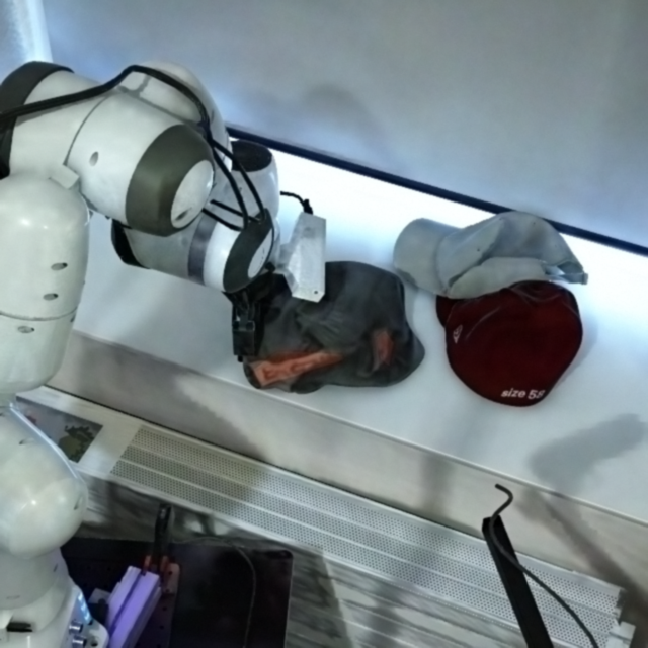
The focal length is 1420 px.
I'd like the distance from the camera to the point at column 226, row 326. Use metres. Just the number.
2.00
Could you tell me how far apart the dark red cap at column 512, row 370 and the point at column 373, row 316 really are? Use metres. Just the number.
0.20
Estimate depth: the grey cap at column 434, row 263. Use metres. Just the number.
2.04
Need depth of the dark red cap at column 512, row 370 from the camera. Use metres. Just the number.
1.88
